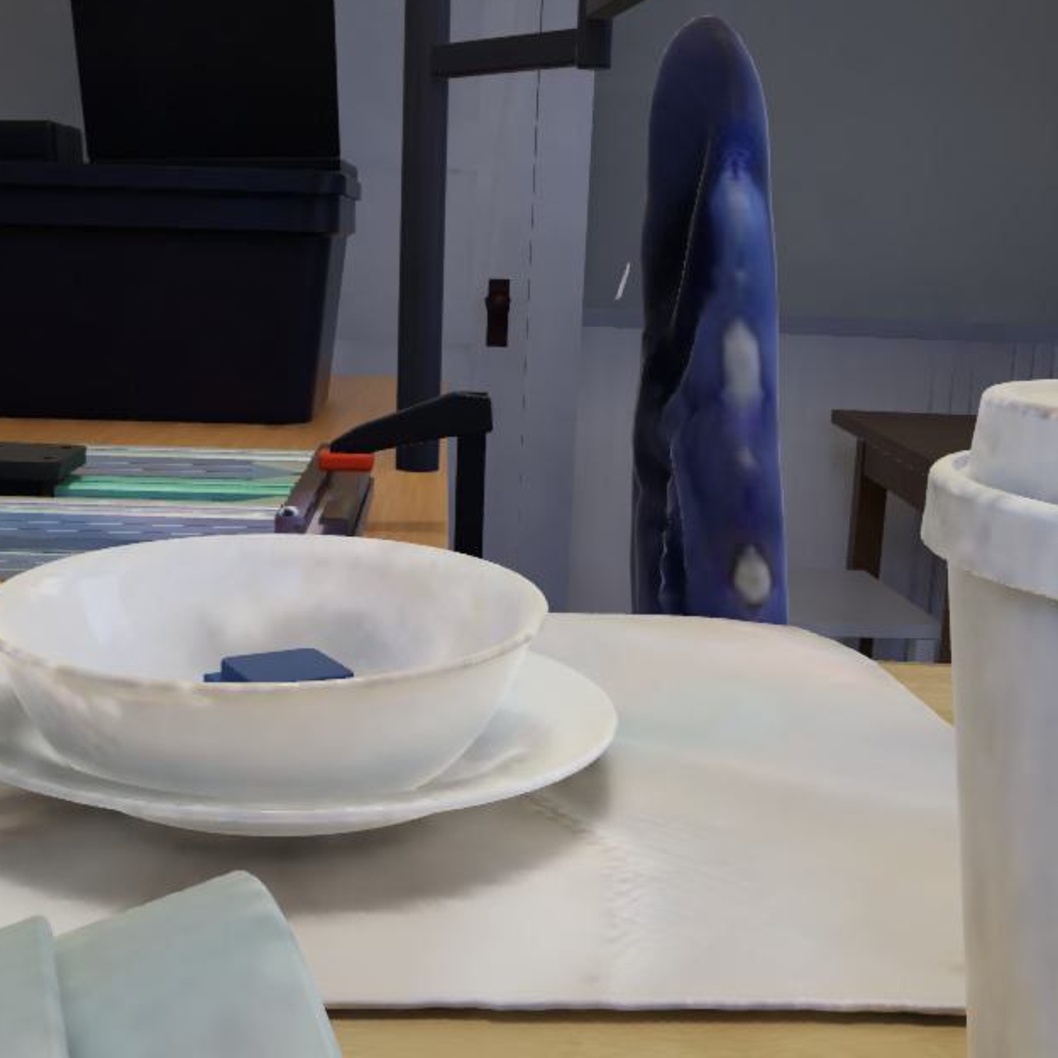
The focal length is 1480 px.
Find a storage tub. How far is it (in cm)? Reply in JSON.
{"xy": [209, 319], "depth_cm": 137.9}
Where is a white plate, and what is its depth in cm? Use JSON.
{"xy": [551, 742], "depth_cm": 36.0}
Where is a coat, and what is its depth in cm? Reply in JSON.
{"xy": [686, 522], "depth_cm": 70.5}
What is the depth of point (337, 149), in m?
1.397
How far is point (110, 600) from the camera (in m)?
0.403
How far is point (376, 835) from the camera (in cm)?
34.1
